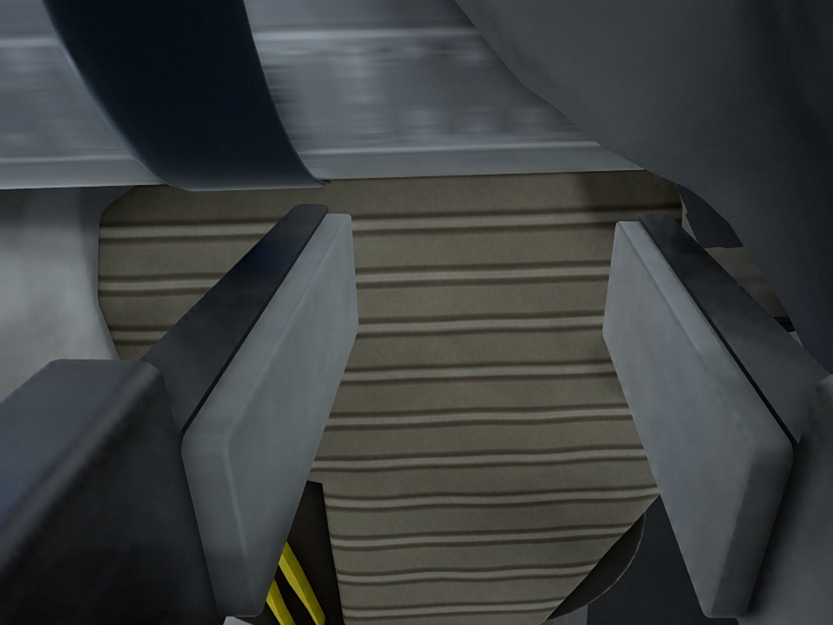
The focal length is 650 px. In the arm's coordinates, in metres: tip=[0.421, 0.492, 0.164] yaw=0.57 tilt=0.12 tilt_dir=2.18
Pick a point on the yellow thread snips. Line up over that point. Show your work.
Yellow thread snips: at (290, 573)
Where the gripper would land: (479, 141)
Offset right in the image ≈ -0.094 m
Offset up in the image ≈ -0.227 m
Image right, in the arm's axes = (cos(yaw), sin(yaw)) = (cos(0.57), sin(0.57)) = (0.842, 0.540)
Image up, in the arm's axes = (-sin(yaw), cos(yaw)) = (-0.540, 0.842)
Move = offset right × image right + offset up × image up = -0.094 × (0.842, 0.540) + (-0.227) × (-0.540, 0.842) = (0.043, -0.242) m
New position = tip + move = (0.421, 0.492) + (0.043, -0.242) = (0.464, 0.250) m
Distance to move = √(0.043² + (-0.242)²) = 0.246 m
Lined up already (within 0.02 m)? 0.246 ≥ 0.02, so no
